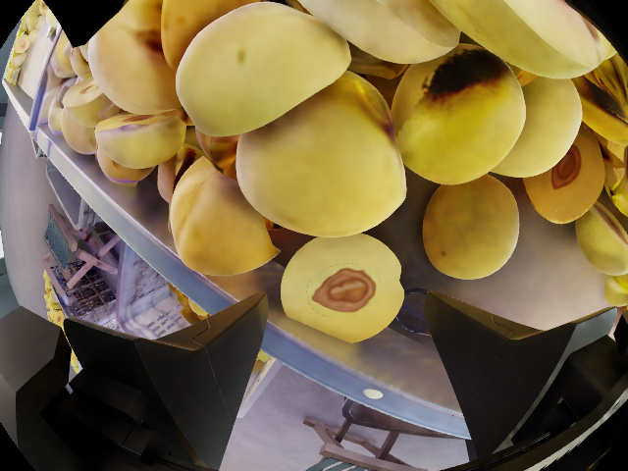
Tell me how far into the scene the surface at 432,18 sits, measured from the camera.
0.048 meters

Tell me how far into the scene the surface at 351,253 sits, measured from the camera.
0.126 meters

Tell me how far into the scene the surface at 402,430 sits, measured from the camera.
0.308 meters

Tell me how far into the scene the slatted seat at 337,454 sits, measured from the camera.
0.380 meters

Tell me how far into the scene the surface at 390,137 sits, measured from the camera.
0.076 meters

